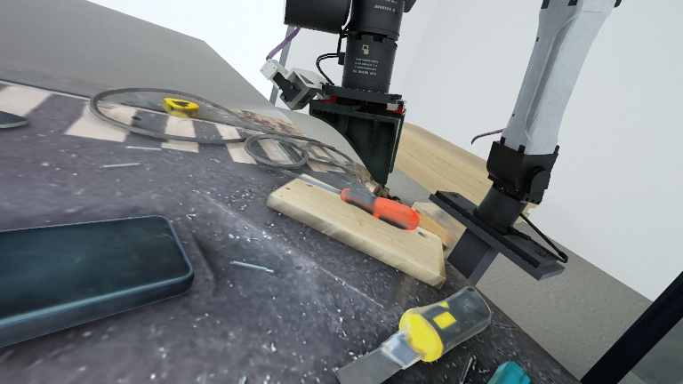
> Need to know the nearer one: the spot at (535, 98) or the black phone @ (87, 265).
black phone @ (87, 265)
> What's the depth of the orange grey screwdriver @ (395, 212) in this frame in centimeters?
35.8
> Say which is more distant from the camera: the yellow tape measure @ (170, 104) or the spot at (474, 319).
yellow tape measure @ (170, 104)
> Work out how far the short wooden block @ (397, 243) is from the camera's viewpoint. Answer in centimeters.
33.6
